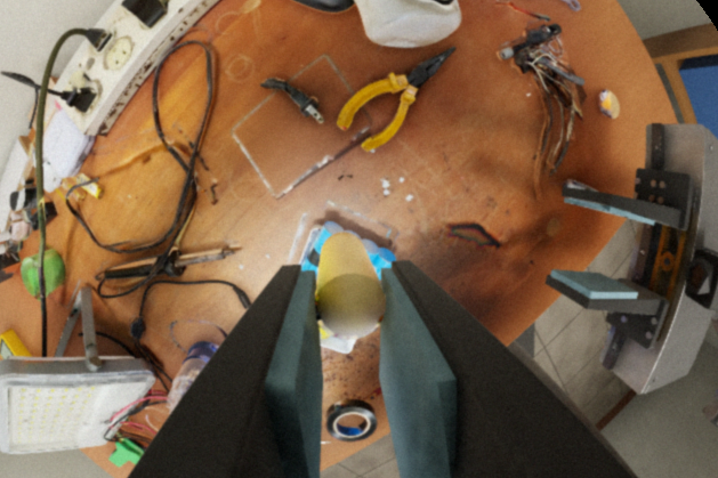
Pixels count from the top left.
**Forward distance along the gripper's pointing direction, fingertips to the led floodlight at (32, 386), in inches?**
3 inches

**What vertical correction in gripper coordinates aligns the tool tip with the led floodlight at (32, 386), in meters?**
0.13 meters down

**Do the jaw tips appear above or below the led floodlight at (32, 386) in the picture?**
above

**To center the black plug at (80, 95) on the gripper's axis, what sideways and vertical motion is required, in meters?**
0.25 meters to the left; 0.14 meters up

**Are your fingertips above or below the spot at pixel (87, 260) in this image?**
below

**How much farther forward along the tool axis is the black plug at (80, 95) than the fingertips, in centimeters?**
18 centimeters

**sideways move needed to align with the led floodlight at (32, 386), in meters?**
0.30 meters to the left

